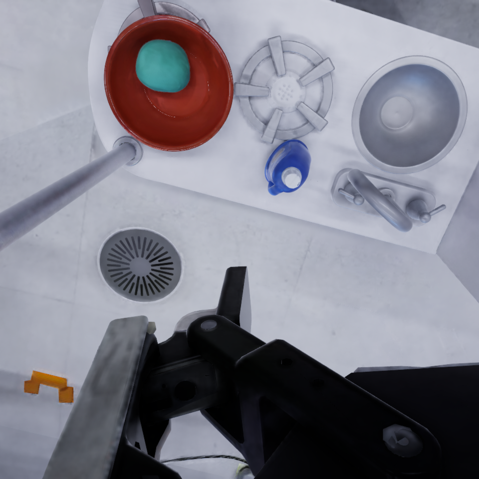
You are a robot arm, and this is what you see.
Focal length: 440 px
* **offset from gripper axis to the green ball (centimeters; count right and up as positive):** (-16.0, +8.1)
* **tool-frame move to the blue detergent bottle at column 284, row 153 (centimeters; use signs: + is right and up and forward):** (-1.7, -3.1, +42.7)
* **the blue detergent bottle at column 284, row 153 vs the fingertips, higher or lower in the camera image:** higher
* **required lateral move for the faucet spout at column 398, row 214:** right
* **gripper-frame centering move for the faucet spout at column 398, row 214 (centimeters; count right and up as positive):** (+11.5, -8.7)
